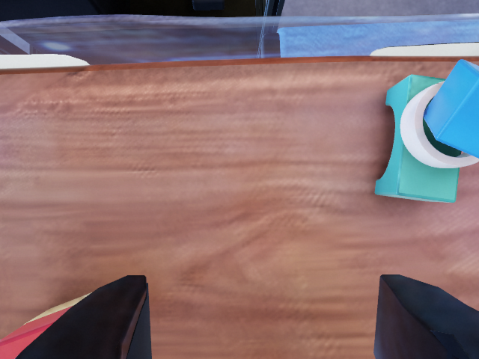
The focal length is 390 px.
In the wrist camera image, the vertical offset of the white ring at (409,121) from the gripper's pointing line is 50 mm up.
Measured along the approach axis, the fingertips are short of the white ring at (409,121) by 96 mm.
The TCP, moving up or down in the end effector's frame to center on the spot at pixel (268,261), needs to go 29 mm down.
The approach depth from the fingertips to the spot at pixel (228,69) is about 143 mm.
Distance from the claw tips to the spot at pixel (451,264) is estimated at 173 mm.
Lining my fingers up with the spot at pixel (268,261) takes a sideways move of 10 mm to the right.
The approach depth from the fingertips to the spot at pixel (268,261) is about 125 mm.
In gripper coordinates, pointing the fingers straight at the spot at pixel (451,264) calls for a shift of 115 mm to the right and 31 mm down.
